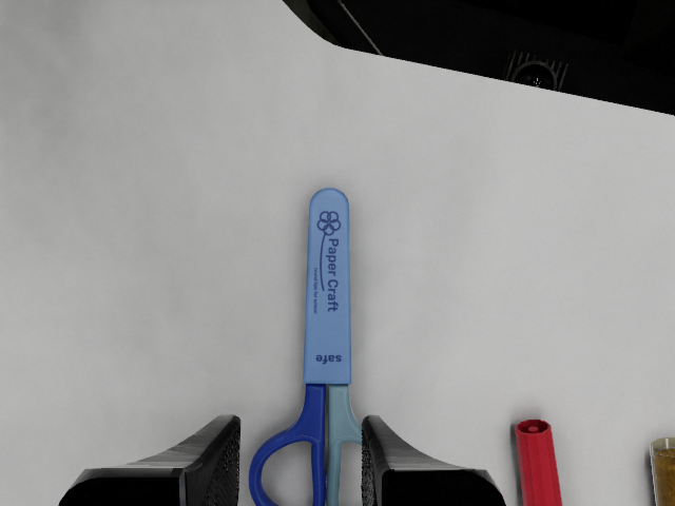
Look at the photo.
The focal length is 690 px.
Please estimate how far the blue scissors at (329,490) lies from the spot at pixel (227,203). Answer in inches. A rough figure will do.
4 inches.
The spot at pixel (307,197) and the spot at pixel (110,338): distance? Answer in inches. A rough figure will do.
3 inches.
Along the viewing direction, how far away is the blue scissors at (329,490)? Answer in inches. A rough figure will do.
10 inches.
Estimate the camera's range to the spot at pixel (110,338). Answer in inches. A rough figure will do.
10 inches.
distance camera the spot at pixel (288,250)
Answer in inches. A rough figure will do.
10 inches.
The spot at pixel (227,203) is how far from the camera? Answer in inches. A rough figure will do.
9 inches.
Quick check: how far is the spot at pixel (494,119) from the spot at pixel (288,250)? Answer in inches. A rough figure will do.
3 inches.
